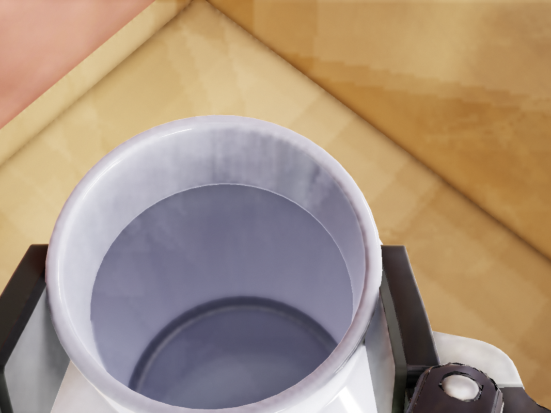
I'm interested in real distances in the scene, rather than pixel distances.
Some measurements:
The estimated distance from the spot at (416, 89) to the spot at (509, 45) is seven centimetres.
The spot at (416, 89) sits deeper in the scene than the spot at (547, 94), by six centimetres.
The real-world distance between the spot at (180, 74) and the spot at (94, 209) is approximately thirty-two centimetres.
